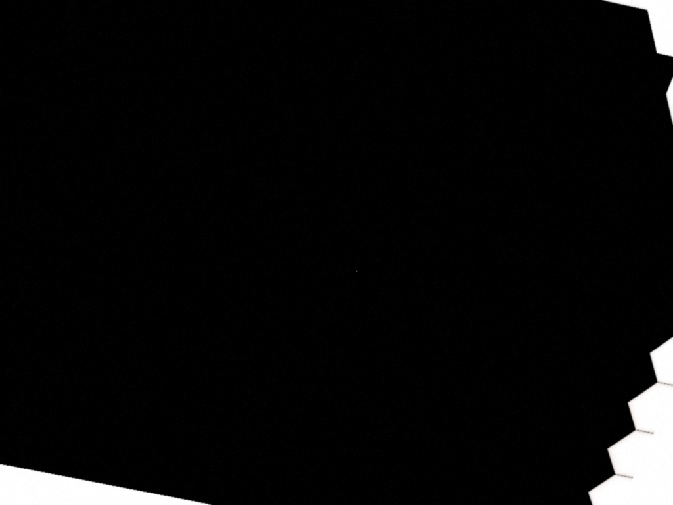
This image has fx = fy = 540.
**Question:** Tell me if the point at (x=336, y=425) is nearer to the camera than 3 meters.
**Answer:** yes

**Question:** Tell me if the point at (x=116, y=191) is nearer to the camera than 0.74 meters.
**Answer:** no

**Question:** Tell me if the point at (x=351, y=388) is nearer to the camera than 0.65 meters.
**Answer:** no

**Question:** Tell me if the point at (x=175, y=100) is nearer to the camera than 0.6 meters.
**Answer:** no

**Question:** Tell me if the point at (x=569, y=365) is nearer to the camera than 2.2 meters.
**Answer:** yes

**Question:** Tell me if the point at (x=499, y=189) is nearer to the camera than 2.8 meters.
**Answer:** yes

